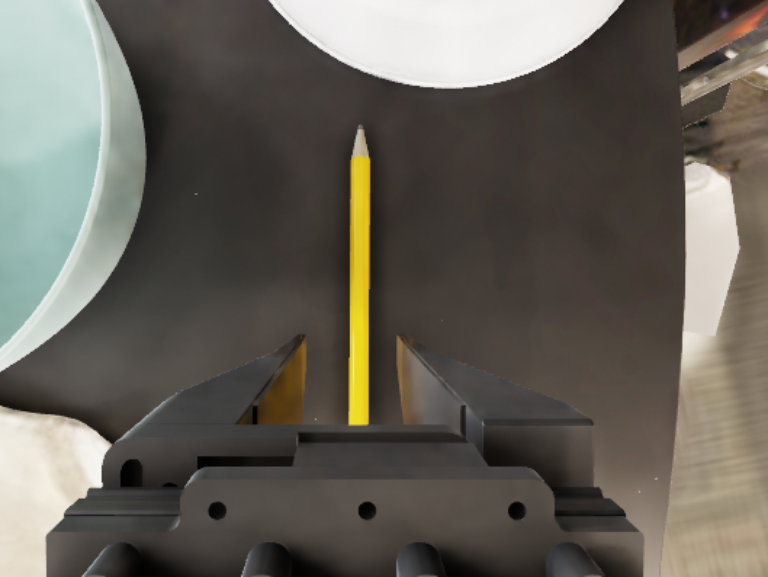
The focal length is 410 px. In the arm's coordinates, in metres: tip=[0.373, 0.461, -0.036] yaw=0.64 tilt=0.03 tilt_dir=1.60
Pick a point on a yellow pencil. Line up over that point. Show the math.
Yellow pencil: pixel (357, 374)
Going straight down, the gripper lands at: (349, 337)
Gap right in the picture ≈ 0.003 m
Gap up in the picture ≈ -0.014 m
Picture right, in the arm's axes = (cos(yaw), sin(yaw)) = (cos(0.64), sin(0.64)) = (0.802, 0.597)
Picture up, in the arm's axes = (-sin(yaw), cos(yaw)) = (-0.597, 0.802)
Move = gap right × picture right + gap up × picture up = 0.003 × (0.802, 0.597) + (-0.014) × (-0.597, 0.802) = (0.011, -0.009) m
Goal = tip + move = (0.373, 0.461) + (0.011, -0.009) = (0.384, 0.452) m
Distance to move = √(0.011² + (-0.009)²) = 0.014 m
Lined up already (within 0.02 m)? 0.014 < 0.02, so yes
